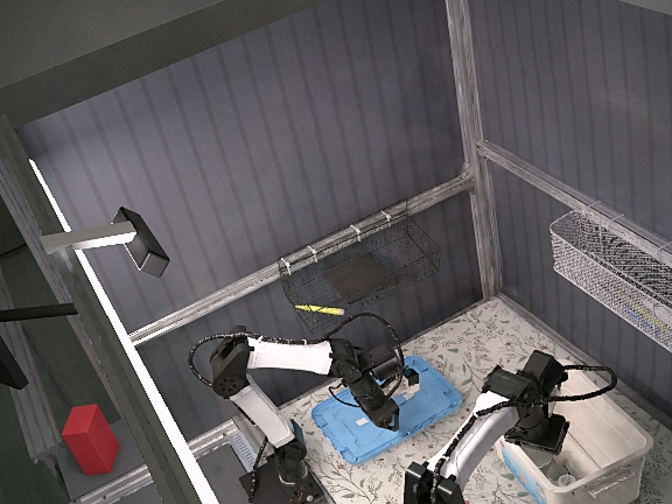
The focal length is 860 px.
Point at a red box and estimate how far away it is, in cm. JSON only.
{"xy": [88, 427], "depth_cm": 213.5}
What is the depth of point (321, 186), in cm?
205.0
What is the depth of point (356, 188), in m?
2.099
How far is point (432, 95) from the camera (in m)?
2.060
